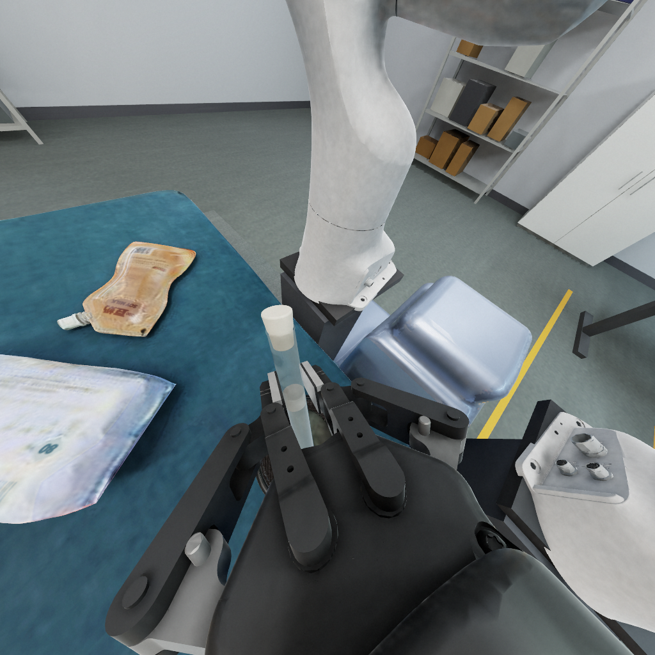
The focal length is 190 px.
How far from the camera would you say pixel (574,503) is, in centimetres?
21.4
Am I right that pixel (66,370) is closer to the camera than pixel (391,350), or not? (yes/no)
yes
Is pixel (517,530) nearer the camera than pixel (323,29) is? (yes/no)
no
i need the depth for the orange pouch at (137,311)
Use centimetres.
27.6
